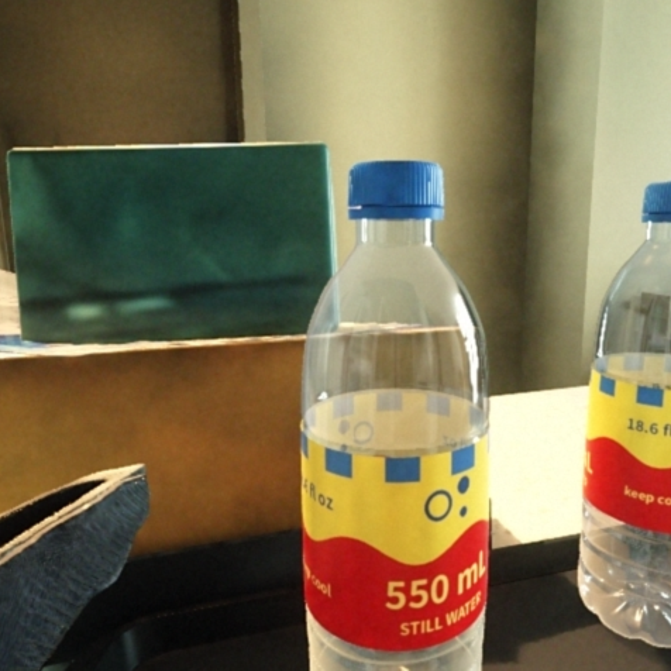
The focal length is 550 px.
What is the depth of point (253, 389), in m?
0.270
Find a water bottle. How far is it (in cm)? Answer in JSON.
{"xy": [422, 395], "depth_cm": 15.7}
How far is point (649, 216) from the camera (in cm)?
23.9
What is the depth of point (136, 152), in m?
0.306
